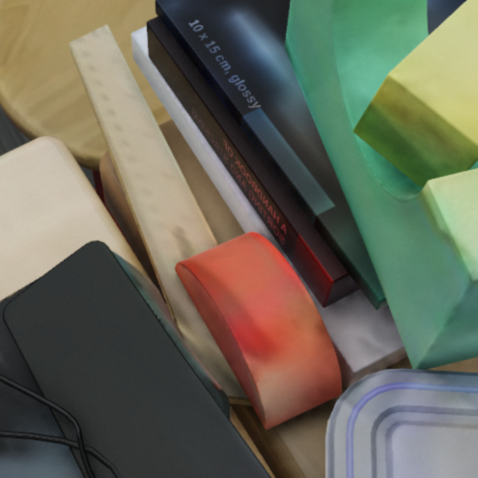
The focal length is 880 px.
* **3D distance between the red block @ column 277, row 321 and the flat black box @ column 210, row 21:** 5.6 inches
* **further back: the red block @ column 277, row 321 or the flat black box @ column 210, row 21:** the flat black box
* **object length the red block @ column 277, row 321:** 3.0 inches
